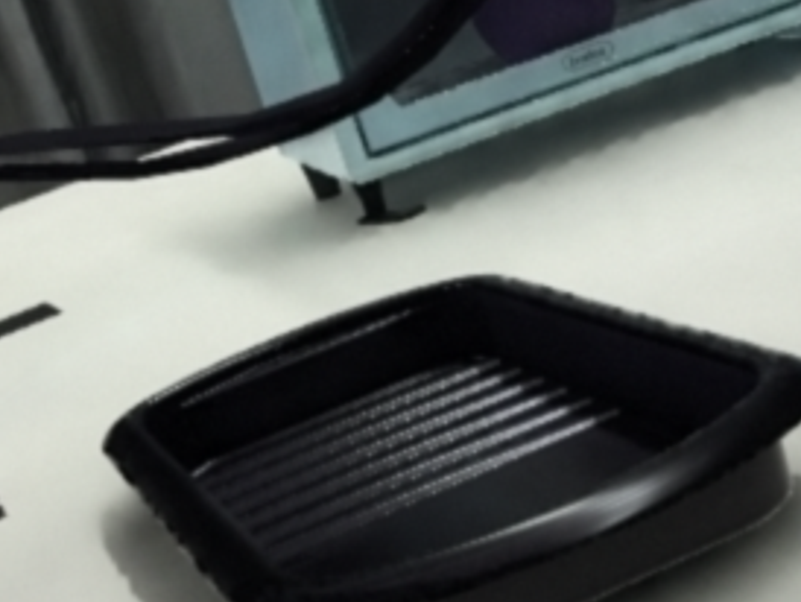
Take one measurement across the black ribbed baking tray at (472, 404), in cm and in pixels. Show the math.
Actual span ≈ 14.8 cm
Edge pixels: (202, 574), (722, 336)
Span in the image = √((722 - 202)² + (574 - 336)²) = 572 px
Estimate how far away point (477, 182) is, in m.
0.906
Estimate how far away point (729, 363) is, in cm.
42.5
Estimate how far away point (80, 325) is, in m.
0.885
